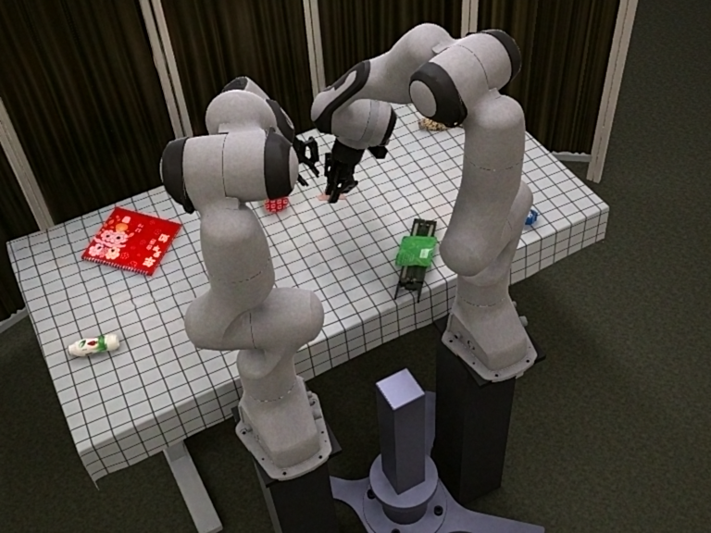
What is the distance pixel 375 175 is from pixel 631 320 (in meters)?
1.095

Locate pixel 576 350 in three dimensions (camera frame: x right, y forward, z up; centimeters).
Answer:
(71.9, 275.8, -27.3)

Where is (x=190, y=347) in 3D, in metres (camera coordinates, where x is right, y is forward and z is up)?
(-0.382, 1.956, -0.187)

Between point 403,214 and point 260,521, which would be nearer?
point 403,214

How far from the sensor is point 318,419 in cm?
179.0

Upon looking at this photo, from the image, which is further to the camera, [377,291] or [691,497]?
[691,497]

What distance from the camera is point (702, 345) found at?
274.0cm

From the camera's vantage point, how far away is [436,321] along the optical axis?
1.948 meters

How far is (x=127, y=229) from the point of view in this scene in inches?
87.38

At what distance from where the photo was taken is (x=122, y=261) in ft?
7.029

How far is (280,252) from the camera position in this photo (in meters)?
2.141

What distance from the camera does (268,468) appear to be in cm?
172.0

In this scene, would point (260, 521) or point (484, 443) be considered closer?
point (484, 443)

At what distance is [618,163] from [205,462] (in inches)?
77.01

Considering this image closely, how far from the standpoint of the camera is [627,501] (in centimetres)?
240.3

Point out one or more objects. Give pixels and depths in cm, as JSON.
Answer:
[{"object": "green flat packet", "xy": [405, 256], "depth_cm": 207.8}, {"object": "spiral-bound calendar", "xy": [136, 248], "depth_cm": 217.0}, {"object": "dark stand", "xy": [409, 279], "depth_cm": 203.4}, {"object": "white bottle", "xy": [99, 346], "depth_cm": 193.8}]

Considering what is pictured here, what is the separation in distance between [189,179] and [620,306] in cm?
195.1

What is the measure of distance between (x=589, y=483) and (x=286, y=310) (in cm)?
134.5
